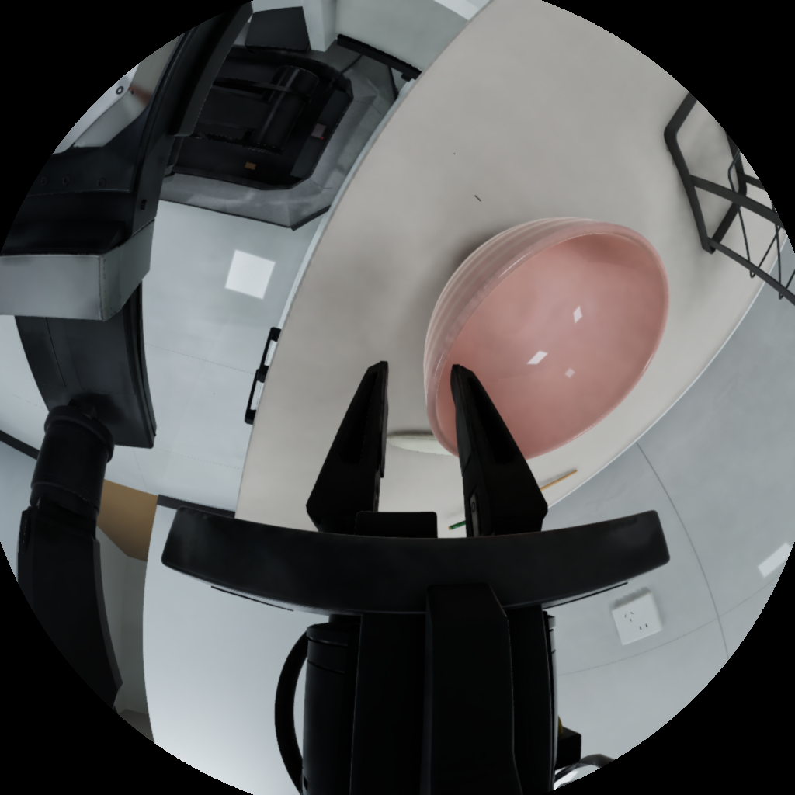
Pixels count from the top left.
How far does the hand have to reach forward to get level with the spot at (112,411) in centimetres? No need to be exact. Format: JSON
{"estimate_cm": 3}

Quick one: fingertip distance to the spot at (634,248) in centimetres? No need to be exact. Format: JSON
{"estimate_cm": 11}

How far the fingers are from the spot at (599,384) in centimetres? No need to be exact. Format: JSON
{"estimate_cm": 13}

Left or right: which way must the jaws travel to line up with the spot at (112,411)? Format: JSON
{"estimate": "left"}

